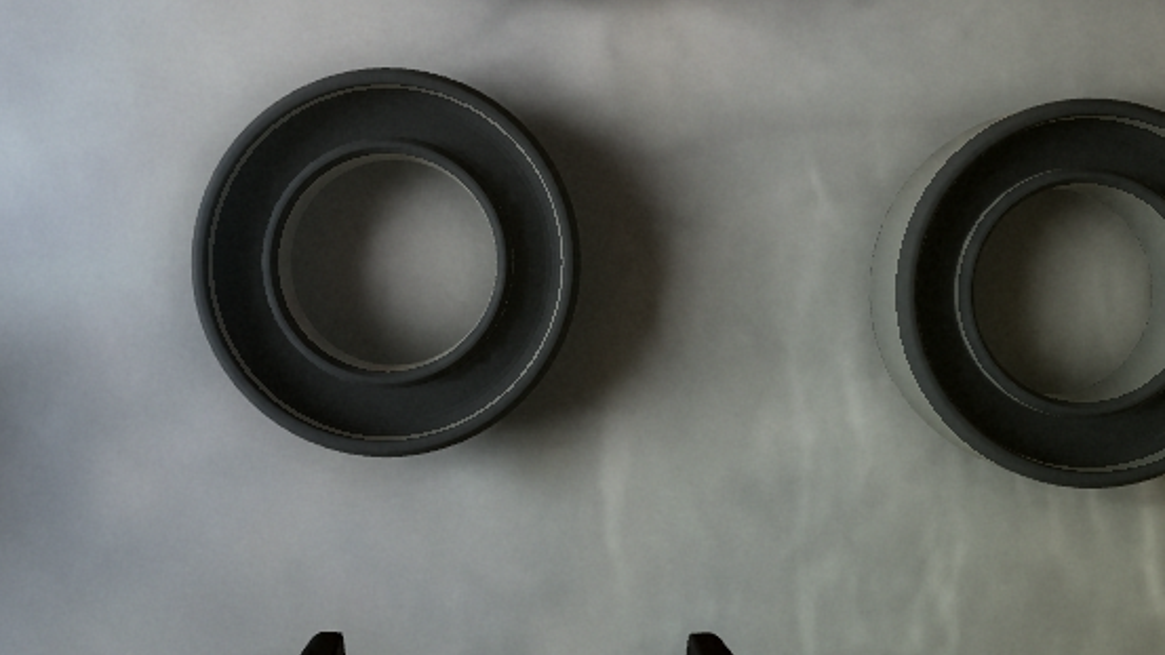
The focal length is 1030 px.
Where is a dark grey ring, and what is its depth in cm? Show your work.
Pixel: (917, 260)
Opposite edges: (1017, 112), (1017, 473)
Size in pixels = 473 - 112 = 361 px
Actual size ~ 6.8 cm
Distance = focal length * actual size / size in pixels = 1030 * 6.8 / 361 = 19.4 cm
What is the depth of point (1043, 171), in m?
0.20
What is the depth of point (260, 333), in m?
0.20
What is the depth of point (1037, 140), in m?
0.20
